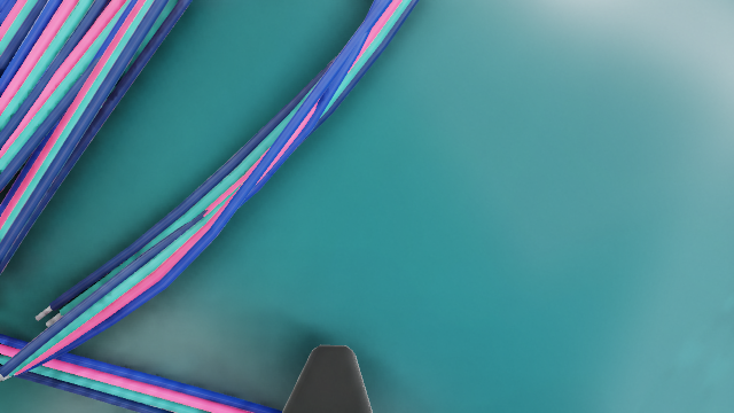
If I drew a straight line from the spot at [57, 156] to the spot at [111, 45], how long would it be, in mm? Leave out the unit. 14
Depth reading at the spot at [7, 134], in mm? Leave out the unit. 83
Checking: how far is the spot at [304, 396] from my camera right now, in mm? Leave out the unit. 79
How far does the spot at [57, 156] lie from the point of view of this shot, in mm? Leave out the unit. 82
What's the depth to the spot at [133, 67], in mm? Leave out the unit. 84
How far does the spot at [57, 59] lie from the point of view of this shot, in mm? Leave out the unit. 82
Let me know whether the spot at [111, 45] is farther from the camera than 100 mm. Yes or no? no
